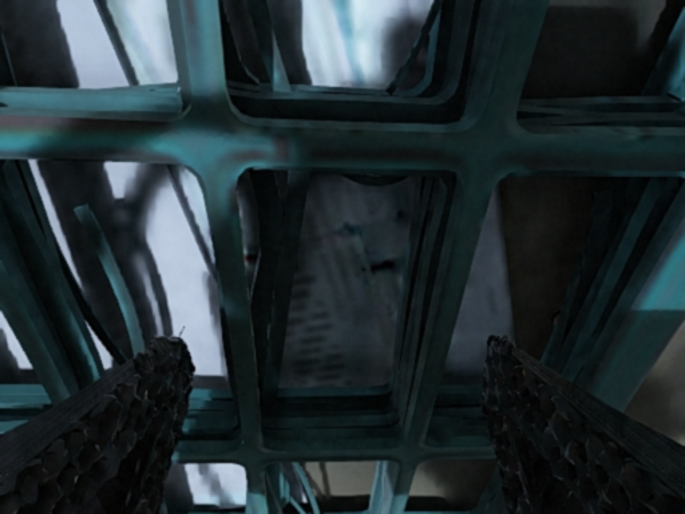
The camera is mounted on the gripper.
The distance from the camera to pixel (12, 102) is 7 cm.
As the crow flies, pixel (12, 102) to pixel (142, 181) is 3 cm.
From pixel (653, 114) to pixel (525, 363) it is 5 cm.
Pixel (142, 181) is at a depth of 9 cm.
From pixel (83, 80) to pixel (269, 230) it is 5 cm.
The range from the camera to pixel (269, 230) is 9 cm.
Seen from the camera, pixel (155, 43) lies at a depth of 8 cm.
